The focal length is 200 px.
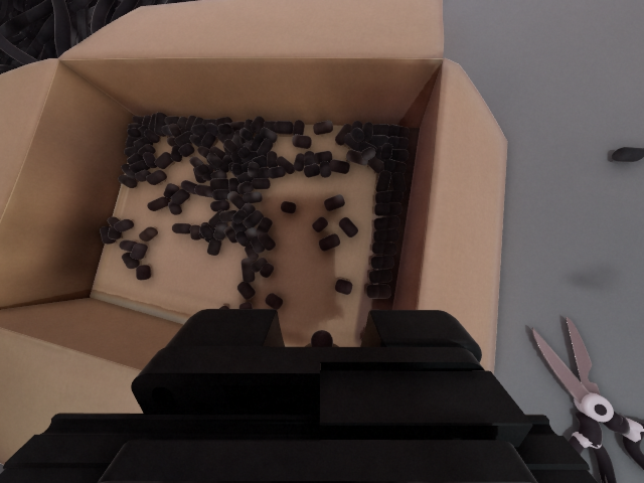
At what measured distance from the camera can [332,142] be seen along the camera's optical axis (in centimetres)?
28.4

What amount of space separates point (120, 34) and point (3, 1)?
0.408 meters

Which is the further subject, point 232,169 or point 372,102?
point 232,169

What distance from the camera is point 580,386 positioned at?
0.717ft

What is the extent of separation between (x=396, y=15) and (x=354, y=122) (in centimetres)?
10.2

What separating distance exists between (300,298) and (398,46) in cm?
28.2

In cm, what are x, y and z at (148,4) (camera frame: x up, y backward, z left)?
(45.5, -39.2, 33.3)

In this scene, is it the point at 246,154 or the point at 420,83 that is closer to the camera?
the point at 420,83

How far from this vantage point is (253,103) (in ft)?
0.892

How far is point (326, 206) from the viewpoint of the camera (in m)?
0.258

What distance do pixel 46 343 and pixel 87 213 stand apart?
0.634 ft

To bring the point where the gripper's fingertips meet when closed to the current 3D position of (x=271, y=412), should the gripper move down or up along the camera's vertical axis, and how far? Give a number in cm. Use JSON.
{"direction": "up", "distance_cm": 4.4}

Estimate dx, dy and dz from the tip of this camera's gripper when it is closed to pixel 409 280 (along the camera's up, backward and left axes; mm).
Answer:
(41, -45, -82)

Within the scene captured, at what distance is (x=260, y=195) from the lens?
0.279 meters

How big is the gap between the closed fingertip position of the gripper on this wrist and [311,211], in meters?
0.175

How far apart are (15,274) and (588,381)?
666 mm

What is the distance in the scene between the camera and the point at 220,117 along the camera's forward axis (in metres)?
0.311

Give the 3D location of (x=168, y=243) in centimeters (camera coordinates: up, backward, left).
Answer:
(-0.2, -30.7, 23.0)

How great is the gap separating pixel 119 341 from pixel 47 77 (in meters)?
0.333

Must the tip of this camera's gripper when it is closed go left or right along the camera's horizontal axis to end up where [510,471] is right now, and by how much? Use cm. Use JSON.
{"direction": "right", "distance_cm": 2.2}

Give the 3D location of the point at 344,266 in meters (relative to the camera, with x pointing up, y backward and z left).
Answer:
(-0.031, -0.259, -0.029)

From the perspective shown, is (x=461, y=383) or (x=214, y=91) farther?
(x=214, y=91)

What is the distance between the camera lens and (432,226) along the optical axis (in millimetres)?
161

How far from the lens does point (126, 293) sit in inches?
12.09

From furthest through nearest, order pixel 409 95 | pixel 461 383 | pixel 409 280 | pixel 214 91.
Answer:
pixel 214 91
pixel 409 95
pixel 409 280
pixel 461 383

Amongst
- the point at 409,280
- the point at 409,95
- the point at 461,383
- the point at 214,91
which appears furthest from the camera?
the point at 214,91

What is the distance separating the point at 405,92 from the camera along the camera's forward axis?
219 mm
